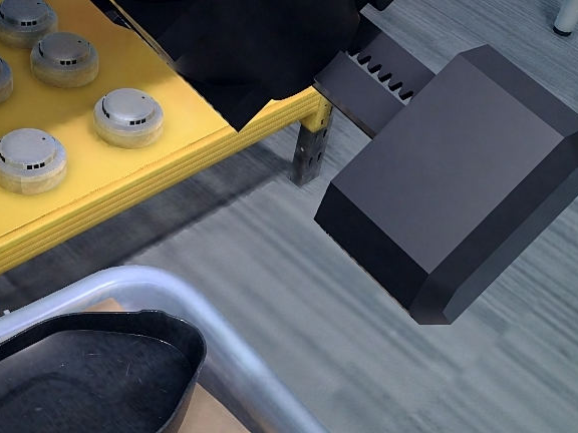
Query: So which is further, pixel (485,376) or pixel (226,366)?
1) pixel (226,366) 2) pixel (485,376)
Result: 2) pixel (485,376)
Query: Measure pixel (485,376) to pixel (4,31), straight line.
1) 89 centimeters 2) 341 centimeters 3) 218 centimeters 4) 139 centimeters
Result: 1) 89 centimeters
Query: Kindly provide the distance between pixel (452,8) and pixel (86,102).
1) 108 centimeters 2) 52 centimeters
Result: 1) 108 centimeters
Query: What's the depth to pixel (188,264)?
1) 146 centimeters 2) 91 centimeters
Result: 1) 146 centimeters
